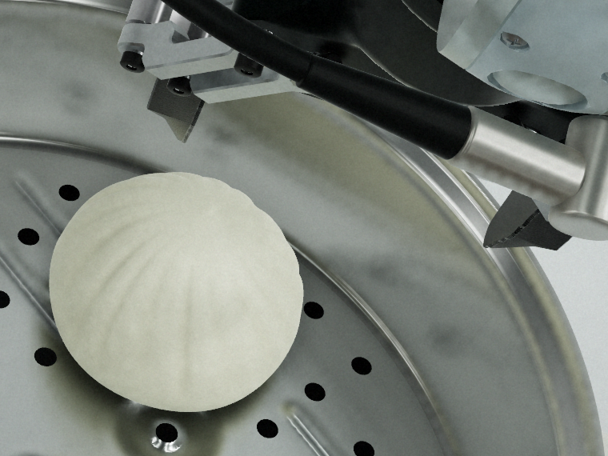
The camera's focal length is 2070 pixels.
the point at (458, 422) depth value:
65.4 cm
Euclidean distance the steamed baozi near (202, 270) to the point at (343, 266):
8.5 cm
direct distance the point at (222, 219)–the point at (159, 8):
12.5 cm
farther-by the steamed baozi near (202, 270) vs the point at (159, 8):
10.7 cm
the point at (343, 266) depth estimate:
67.9 cm
